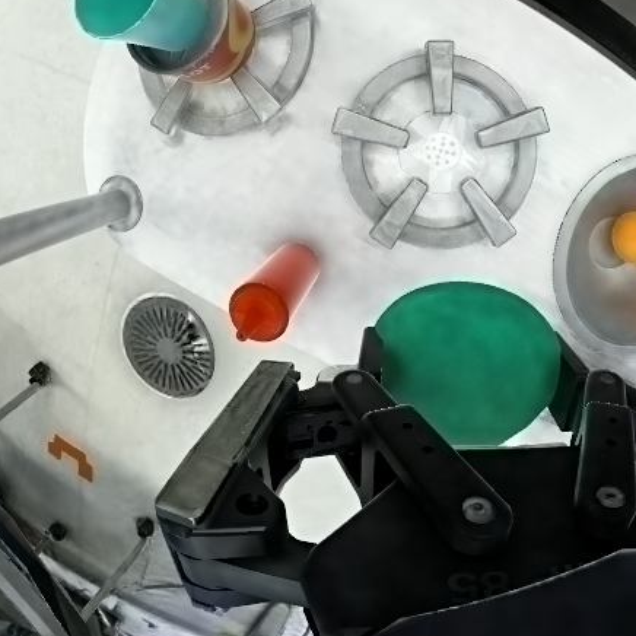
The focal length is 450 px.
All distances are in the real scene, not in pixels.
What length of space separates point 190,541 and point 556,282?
30.1 centimetres

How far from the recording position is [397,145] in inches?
10.14

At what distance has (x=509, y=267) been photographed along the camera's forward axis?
298mm

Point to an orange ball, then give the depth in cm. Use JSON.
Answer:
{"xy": [630, 232], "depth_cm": 29.4}

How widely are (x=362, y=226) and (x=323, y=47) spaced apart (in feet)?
0.418

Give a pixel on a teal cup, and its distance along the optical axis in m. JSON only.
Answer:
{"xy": [167, 0], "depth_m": 0.152}

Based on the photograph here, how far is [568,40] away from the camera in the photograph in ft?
0.758

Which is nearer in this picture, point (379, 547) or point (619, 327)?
point (379, 547)

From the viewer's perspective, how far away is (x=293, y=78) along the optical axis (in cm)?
26.3

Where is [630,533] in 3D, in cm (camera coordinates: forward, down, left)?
(6.2, 4.2, -5.5)

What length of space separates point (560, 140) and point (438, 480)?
0.276m

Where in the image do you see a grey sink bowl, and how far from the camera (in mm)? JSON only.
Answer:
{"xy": [630, 307], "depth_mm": 330}

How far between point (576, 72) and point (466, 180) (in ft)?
0.386

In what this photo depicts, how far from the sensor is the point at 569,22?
0.542 m

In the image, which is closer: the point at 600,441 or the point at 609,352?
the point at 600,441

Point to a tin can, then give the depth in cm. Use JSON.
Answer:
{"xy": [238, 19], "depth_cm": 21.2}

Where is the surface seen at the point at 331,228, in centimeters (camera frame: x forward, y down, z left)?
(30.8, -6.2, -0.9)

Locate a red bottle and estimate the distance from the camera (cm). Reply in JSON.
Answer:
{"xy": [266, 314], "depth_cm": 23.6}

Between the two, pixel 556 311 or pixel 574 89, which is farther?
pixel 556 311

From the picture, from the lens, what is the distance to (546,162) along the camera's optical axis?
266 millimetres

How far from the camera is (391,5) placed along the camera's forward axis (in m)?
0.244

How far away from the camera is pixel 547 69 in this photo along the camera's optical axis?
0.794 feet
